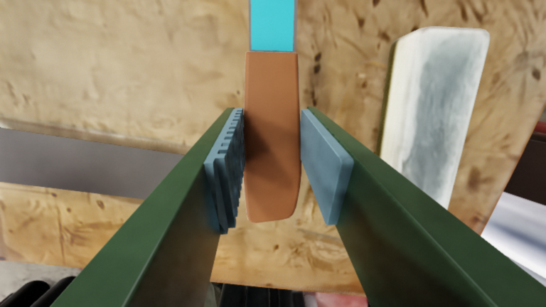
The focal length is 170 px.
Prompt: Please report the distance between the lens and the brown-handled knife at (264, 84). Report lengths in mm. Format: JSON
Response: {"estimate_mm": 74}

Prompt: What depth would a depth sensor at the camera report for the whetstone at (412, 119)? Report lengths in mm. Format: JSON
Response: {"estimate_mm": 145}

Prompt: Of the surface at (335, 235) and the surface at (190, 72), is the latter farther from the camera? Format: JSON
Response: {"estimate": false}

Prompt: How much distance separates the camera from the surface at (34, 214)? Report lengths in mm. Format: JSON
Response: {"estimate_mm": 182}

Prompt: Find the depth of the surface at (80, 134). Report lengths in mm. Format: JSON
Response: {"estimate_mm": 167}

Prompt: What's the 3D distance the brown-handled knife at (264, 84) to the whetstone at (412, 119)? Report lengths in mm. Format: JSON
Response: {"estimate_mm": 142}

